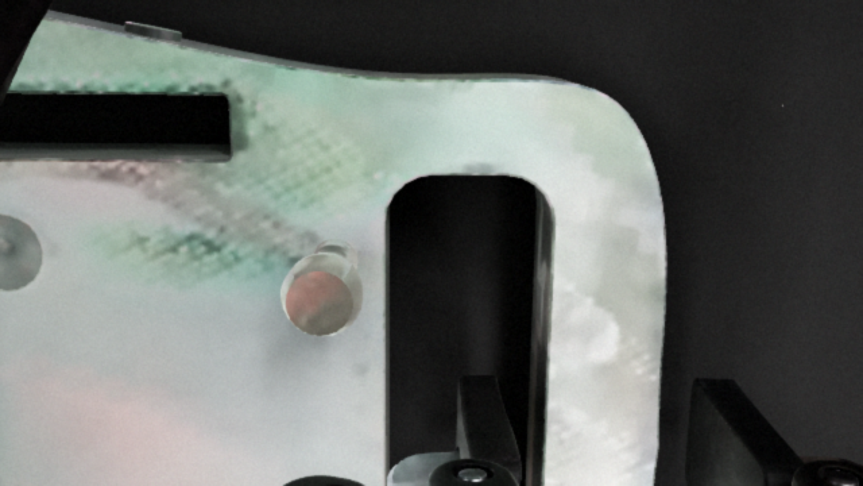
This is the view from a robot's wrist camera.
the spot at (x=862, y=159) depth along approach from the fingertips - 13mm
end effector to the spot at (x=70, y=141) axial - 12mm
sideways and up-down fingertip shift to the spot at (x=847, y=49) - right: 47mm, then up: 68mm
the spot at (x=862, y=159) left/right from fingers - right: 52mm
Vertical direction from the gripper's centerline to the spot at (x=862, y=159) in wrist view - up
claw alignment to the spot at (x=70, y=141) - left: 97mm, then up: 51mm
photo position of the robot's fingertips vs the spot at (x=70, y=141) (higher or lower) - lower
